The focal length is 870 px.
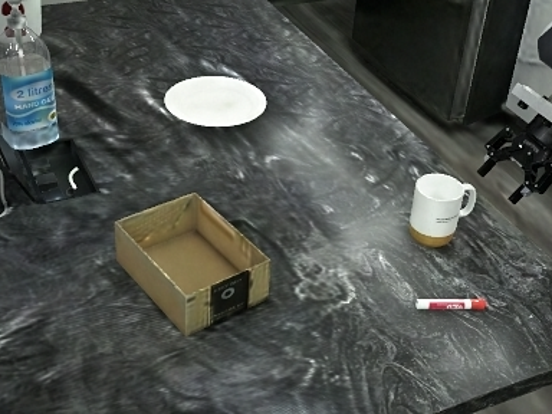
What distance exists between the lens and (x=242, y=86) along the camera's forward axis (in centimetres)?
205.8

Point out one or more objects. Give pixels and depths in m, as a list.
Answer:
- brown cardboard box (170,266): 1.532 m
- white mug (426,230): 1.597 m
- hand sanitizer bottle (23,69): 1.709 m
- white plate (214,95): 2.042 m

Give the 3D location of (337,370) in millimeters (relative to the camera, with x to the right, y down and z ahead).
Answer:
(95, 254, 1361)

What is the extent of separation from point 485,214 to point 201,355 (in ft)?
2.207

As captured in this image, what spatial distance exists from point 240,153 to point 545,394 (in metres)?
1.391

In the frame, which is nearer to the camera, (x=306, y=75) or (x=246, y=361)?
(x=246, y=361)

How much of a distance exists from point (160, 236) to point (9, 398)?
41.2 cm

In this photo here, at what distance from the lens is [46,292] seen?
146.6 centimetres

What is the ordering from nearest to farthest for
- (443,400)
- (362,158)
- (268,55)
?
1. (443,400)
2. (362,158)
3. (268,55)

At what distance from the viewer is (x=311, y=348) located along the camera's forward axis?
4.578 ft

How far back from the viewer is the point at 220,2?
248.8 cm

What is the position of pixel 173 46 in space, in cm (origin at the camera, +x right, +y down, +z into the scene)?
(-26.2, -40.9, 223.9)

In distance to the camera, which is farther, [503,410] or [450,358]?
[503,410]

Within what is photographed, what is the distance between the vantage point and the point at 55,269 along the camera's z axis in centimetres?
151.4

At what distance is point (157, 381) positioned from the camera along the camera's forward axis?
1.321 metres

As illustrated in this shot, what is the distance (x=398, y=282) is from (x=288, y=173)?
0.382 meters

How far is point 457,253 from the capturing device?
161.6cm

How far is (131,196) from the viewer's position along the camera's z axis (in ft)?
5.583
